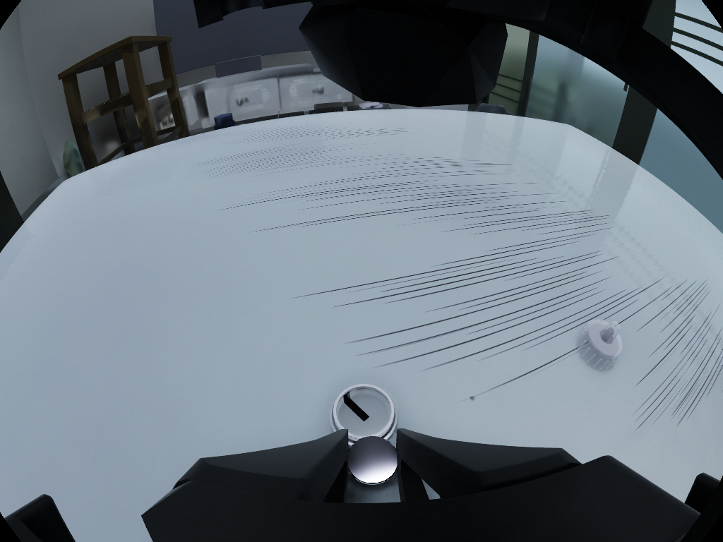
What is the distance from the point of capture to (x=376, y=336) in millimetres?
154

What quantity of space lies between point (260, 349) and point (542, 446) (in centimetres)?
14.9

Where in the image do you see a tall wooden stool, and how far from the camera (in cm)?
(135, 93), 80.6 cm

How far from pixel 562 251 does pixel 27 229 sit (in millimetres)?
706

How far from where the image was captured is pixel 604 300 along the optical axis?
0.17m

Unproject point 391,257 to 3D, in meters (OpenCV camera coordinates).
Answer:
(0.020, -0.009, 0.201)

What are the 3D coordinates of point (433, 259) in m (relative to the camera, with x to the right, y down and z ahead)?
(0.049, -0.008, 0.200)

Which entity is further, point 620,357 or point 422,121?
point 422,121

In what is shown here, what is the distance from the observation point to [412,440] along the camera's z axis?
0.07 meters

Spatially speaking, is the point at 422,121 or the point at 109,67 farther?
the point at 109,67

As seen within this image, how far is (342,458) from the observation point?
0.08m

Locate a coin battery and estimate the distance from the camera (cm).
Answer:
(381,464), 9.6 cm

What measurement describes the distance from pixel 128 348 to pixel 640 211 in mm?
564

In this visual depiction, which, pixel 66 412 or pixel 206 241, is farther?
pixel 206 241

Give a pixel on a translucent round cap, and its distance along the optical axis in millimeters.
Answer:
(592, 348), 130 millimeters

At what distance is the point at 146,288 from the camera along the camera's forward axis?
17.6cm

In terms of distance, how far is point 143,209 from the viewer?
10.22 inches

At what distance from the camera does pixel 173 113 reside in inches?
49.31

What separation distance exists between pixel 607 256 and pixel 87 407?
0.40 metres

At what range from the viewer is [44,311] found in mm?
152
